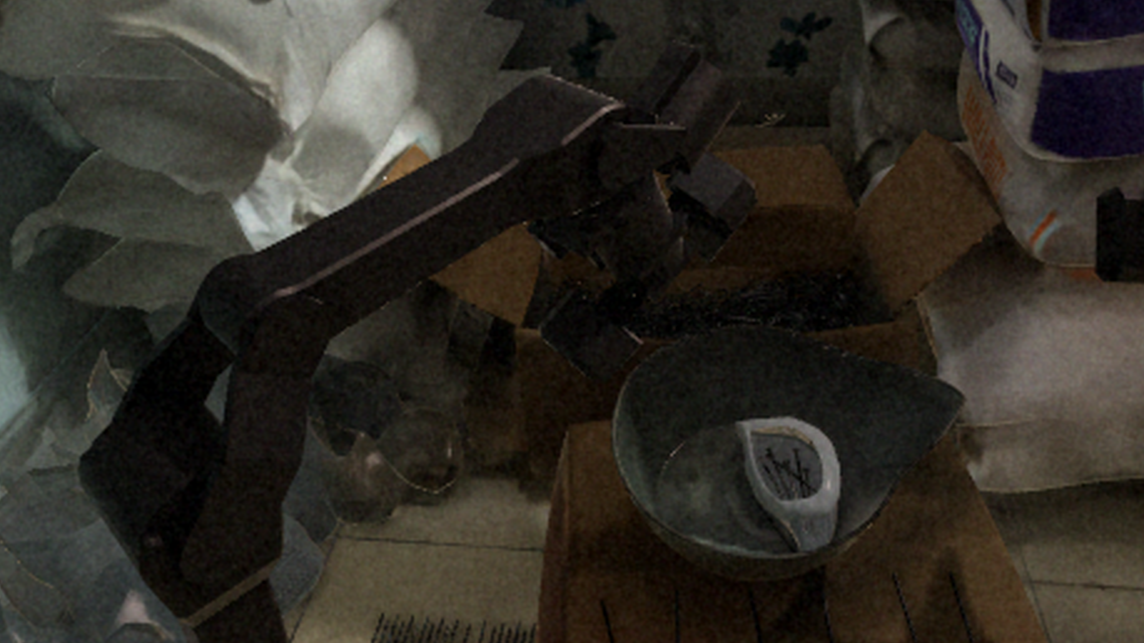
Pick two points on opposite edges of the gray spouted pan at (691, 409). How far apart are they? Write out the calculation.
Physical size ≈ 24.6 cm
Opposite edges: (615, 408), (891, 495)
Size in pixels = √((891 - 615)² + (495 - 408)²) = 289 px
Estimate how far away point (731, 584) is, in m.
0.681
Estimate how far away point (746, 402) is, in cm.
81.2
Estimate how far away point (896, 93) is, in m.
1.122
